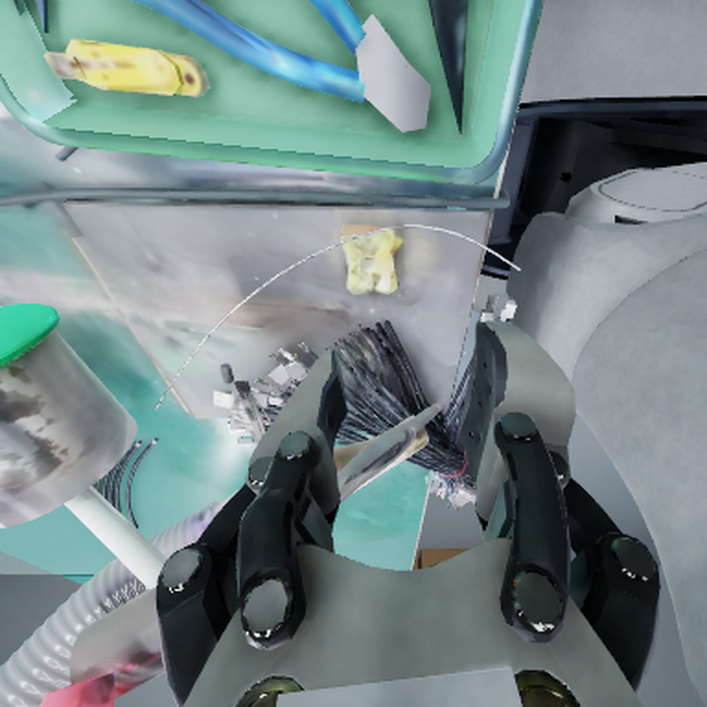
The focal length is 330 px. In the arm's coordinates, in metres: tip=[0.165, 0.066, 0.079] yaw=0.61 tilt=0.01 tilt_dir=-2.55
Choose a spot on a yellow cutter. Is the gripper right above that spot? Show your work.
Yellow cutter: at (116, 57)
Going straight down, the gripper lands at: (402, 243)
Error right in the picture ≈ -0.118 m
Error up in the picture ≈ 0.092 m
Picture right, in the arm's axes = (cos(yaw), sin(yaw)) = (cos(0.61), sin(0.61)) = (0.820, 0.573)
Picture up, in the arm's axes = (-sin(yaw), cos(yaw)) = (-0.573, 0.820)
Move = error right × picture right + error up × picture up = -0.118 × (0.820, 0.573) + 0.092 × (-0.573, 0.820) = (-0.149, 0.008) m
Target = tip + move = (0.165, 0.066) + (-0.149, 0.008) = (0.016, 0.074) m
Distance to move = √((-0.149)² + 0.008²) = 0.149 m
Lined up (within 0.02 m)? 0.149 ≥ 0.02, so no
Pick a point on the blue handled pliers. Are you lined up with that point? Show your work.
Blue handled pliers: at (394, 80)
Going straight down, the gripper lands at: (402, 243)
Error right in the picture ≈ 0.000 m
Error up in the picture ≈ 0.079 m
Picture right, in the arm's axes = (cos(yaw), sin(yaw)) = (cos(0.61), sin(0.61)) = (0.820, 0.573)
Picture up, in the arm's axes = (-sin(yaw), cos(yaw)) = (-0.573, 0.820)
Move = error right × picture right + error up × picture up = 0.000 × (0.820, 0.573) + 0.079 × (-0.573, 0.820) = (-0.045, 0.065) m
Target = tip + move = (0.165, 0.066) + (-0.045, 0.065) = (0.120, 0.131) m
Distance to move = √((-0.045)² + 0.065²) = 0.079 m
Lined up (within 0.02 m)? 0.079 ≥ 0.02, so no
